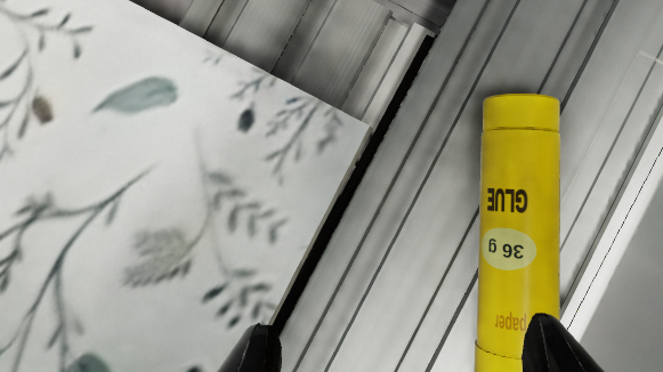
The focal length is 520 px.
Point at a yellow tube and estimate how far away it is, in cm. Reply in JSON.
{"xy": [507, 288], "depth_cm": 15.0}
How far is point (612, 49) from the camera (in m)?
0.178
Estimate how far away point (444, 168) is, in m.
0.178
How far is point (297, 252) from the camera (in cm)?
17.3
